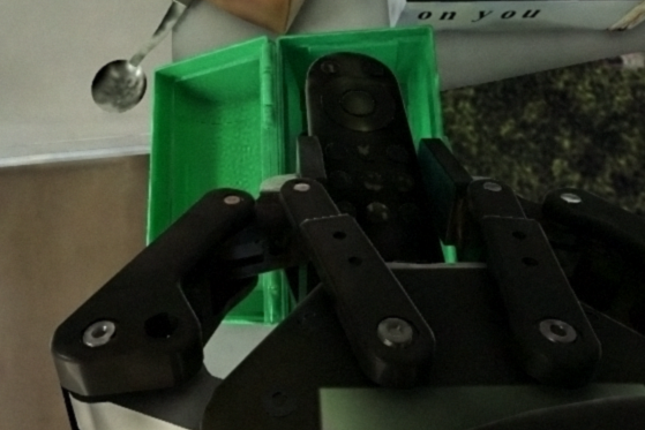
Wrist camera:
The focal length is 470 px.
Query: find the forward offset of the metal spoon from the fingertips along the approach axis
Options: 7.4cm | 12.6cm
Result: 12.6cm
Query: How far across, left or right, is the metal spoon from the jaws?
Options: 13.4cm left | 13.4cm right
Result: 13.4cm left
